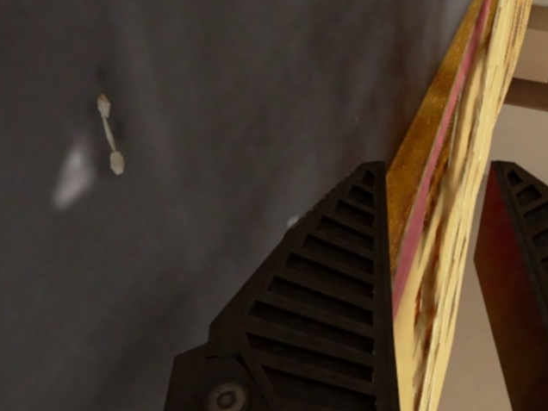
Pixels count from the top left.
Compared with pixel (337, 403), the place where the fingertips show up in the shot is higher.
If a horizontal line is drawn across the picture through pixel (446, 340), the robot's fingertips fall above it.
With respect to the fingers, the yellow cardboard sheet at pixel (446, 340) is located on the right.
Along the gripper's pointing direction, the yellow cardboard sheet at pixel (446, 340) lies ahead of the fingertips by 12.4 centimetres.
